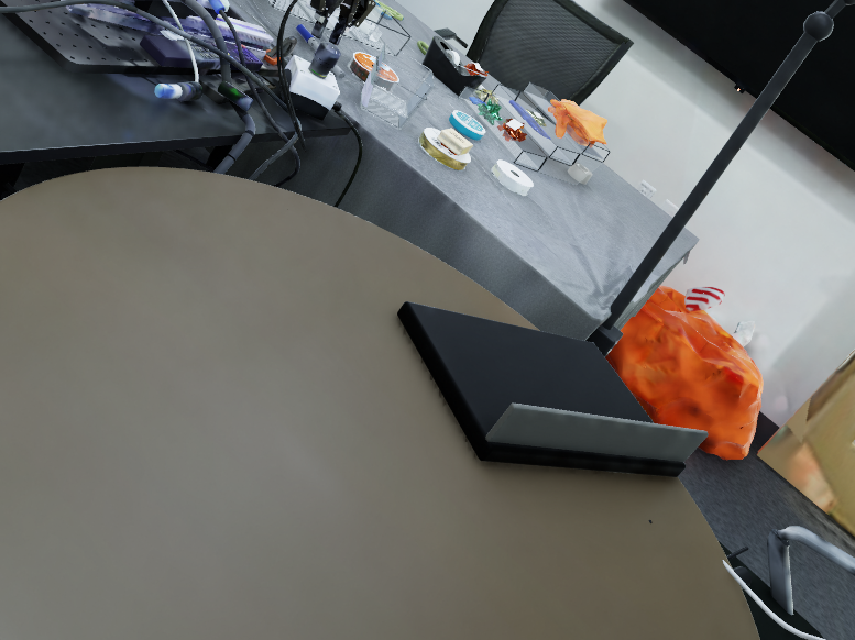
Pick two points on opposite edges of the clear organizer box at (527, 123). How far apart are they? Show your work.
Actual size ≈ 28.4 cm
Opposite edges: (494, 89), (583, 179)
Size in the image = √((583 - 494)² + (179 - 89)²) = 127 px
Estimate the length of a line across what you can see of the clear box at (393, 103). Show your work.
Actual size ≈ 10.5 cm
Opposite edges: (366, 80), (410, 117)
Size in the image = √((410 - 366)² + (117 - 80)²) = 57 px
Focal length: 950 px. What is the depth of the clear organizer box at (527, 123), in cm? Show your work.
Distance = focal length × actual size / size in the image = 950 × 28.4 / 127 = 212.4 cm
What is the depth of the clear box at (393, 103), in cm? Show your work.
Distance = focal length × actual size / size in the image = 950 × 10.5 / 57 = 175.0 cm
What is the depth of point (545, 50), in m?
3.087
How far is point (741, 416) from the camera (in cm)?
297.5
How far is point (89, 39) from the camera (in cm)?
121.5
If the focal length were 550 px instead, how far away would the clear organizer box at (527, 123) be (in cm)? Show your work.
Distance = focal length × actual size / size in the image = 550 × 28.4 / 127 = 123.0 cm
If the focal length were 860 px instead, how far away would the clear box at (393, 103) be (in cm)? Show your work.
Distance = focal length × actual size / size in the image = 860 × 10.5 / 57 = 158.4 cm
